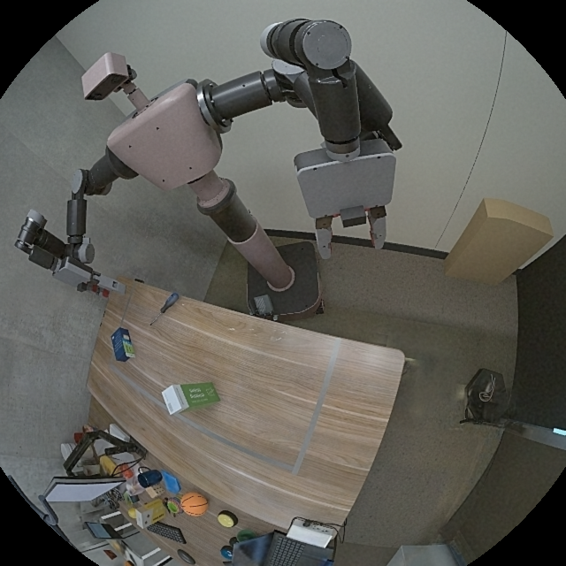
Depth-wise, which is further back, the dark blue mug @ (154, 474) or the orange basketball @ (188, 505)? the dark blue mug
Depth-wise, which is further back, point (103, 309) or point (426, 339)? point (426, 339)
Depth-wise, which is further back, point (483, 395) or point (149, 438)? point (483, 395)
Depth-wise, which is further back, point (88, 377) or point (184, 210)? point (184, 210)
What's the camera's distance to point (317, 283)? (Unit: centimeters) 144.9 centimetres
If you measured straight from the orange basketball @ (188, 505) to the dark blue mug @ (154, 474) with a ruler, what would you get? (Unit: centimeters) 25.4 centimetres
